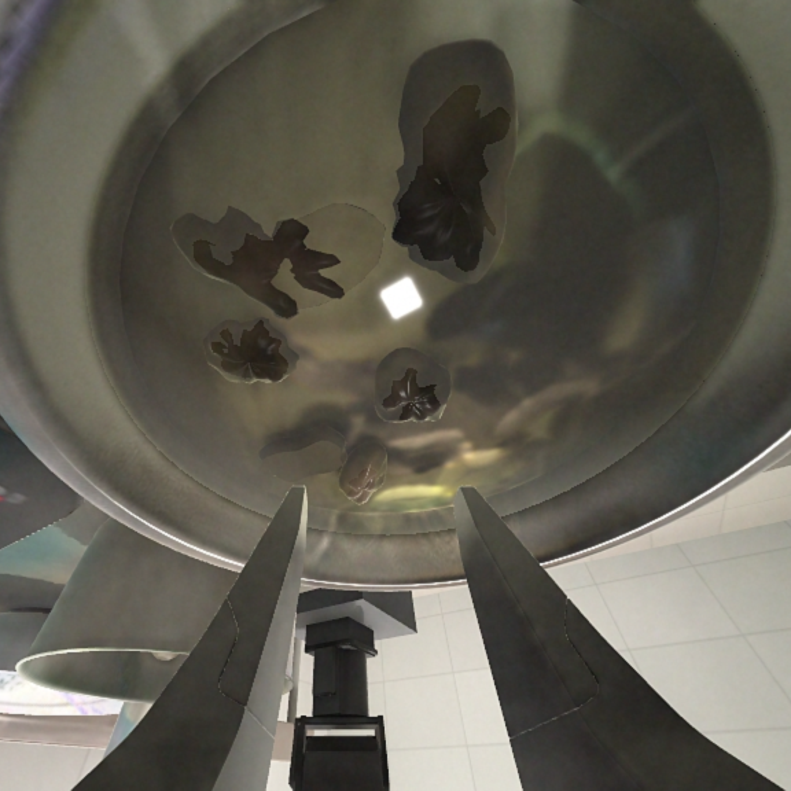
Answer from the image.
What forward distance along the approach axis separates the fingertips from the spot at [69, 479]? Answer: Approx. 0.8 cm.
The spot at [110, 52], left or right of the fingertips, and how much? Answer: It comes to 4.8 cm to the left.
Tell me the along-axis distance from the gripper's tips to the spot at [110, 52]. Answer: 1.7 cm forward.
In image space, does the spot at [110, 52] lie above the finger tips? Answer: Yes.
